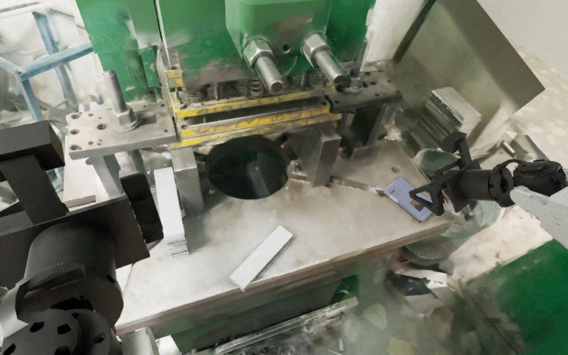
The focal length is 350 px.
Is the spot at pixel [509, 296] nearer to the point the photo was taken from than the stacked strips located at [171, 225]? no
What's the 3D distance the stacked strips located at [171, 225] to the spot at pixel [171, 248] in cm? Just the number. 5.3
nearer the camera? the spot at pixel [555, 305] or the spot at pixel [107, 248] spot at pixel [107, 248]
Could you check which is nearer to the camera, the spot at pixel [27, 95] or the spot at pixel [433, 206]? spot at pixel [433, 206]
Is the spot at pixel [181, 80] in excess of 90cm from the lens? no
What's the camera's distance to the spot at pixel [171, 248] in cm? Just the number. 65.2
